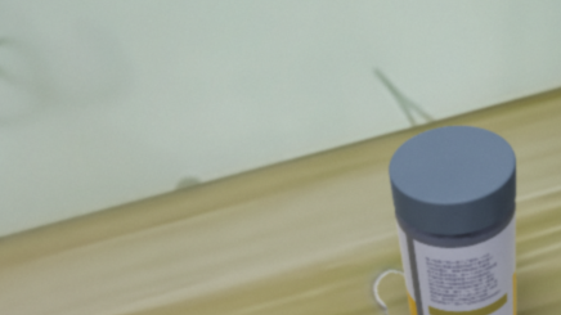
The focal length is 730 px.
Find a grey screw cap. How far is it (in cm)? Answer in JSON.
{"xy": [456, 194], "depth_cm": 28.3}
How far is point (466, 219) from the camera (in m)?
0.286
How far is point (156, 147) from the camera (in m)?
0.474
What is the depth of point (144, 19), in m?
0.414
